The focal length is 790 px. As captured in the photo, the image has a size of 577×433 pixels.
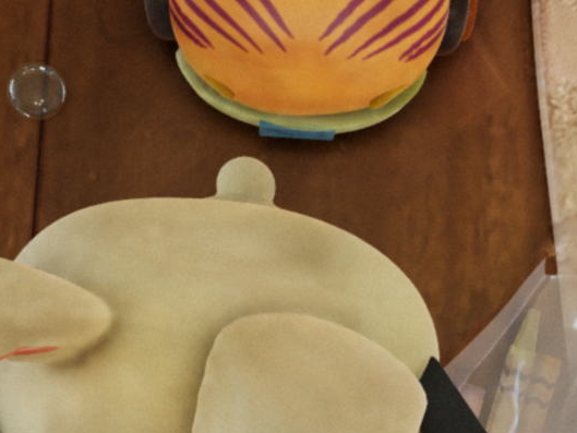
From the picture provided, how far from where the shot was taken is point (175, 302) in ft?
0.286

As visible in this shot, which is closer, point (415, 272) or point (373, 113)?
point (373, 113)

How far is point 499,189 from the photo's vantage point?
0.254 meters

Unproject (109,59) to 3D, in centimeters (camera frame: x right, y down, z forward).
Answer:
(-5.8, -5.1, 25.5)

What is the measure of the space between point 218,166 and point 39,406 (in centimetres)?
17.1

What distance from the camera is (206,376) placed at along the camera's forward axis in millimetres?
68

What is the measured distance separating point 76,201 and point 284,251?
6.54 inches

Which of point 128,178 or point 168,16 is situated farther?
point 128,178

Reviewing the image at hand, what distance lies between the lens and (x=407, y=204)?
0.831 feet

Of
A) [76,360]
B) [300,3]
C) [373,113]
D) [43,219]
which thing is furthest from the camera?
[43,219]

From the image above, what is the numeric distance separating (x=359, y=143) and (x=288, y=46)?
0.193 ft

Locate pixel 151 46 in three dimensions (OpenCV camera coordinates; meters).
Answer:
(-0.045, -0.055, 0.255)

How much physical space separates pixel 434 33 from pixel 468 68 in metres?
0.050

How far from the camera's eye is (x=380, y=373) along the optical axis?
66mm

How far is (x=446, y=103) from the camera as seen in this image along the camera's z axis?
256mm

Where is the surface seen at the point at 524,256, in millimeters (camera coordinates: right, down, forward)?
(74, 13, 253)

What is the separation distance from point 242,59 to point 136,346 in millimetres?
135

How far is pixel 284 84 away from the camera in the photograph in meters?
0.212

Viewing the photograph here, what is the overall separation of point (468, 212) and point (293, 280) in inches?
6.66

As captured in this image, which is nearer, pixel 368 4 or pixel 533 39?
pixel 368 4

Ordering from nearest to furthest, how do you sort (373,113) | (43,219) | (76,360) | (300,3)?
1. (76,360)
2. (300,3)
3. (373,113)
4. (43,219)

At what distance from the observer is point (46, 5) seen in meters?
0.256

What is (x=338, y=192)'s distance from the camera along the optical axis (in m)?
0.253
